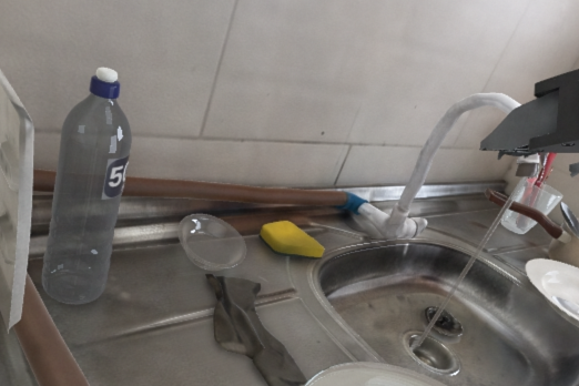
Quick check: width of the clear plastic bottle at (83, 169), in cm?
Answer:
Looks like 5.9 cm.
How far into the scene is the grey cloth, counting from the camera, in cm?
Answer:
It's 53.5 cm away.
Need depth of the clear plastic bottle at (83, 169) from the camera. [cm]
Answer:
The depth is 43.5 cm.
